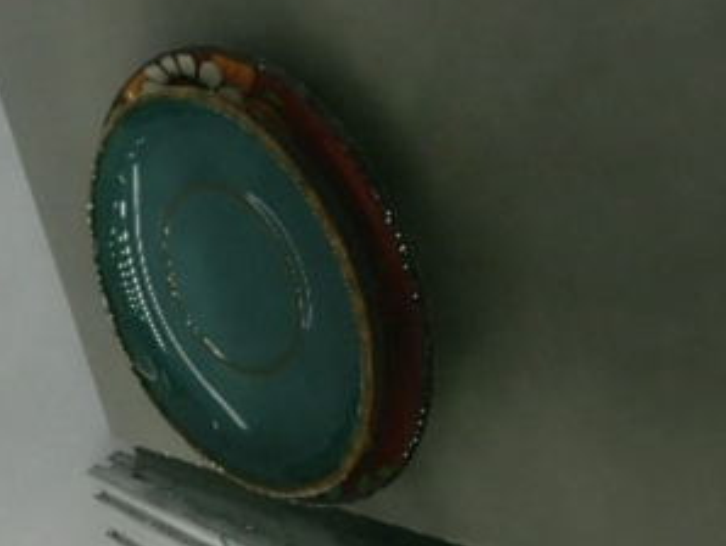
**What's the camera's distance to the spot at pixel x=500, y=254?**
approx. 14.3 centimetres

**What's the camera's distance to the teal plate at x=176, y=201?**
approx. 18.4 centimetres

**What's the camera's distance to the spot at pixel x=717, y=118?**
approx. 11.1 centimetres

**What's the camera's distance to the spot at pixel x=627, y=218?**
approx. 12.6 centimetres

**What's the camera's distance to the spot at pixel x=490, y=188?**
approx. 13.8 centimetres

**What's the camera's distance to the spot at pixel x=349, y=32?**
approx. 13.9 centimetres

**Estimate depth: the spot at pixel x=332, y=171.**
approx. 14.4 centimetres

